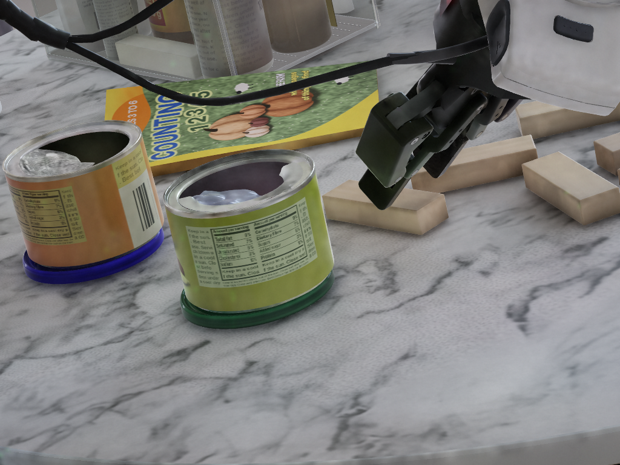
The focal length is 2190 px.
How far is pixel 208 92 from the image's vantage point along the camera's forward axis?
151.7 cm

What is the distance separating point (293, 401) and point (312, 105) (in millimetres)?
416

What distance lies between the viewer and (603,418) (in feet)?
3.310

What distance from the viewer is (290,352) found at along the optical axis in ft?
3.752

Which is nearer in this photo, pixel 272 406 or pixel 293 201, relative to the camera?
pixel 272 406

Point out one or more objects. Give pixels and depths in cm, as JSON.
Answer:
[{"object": "wooden block", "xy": [549, 183], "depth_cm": 123.9}]

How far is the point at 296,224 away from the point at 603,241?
16.7 cm

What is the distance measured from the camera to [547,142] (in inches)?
52.67

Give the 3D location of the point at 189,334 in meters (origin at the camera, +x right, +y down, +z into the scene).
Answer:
(-0.066, 0.055, 1.191)

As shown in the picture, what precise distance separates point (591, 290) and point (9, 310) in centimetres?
35.0

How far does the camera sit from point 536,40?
3.445 ft

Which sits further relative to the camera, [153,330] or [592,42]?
[153,330]

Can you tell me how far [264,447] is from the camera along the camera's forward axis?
105.3 centimetres

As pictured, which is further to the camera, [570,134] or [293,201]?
[570,134]

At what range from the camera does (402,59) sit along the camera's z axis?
1071 millimetres

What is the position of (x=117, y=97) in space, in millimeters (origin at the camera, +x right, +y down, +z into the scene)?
(-134, -94, 1528)

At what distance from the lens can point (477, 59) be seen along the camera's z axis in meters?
1.120

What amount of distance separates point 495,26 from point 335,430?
0.211 m
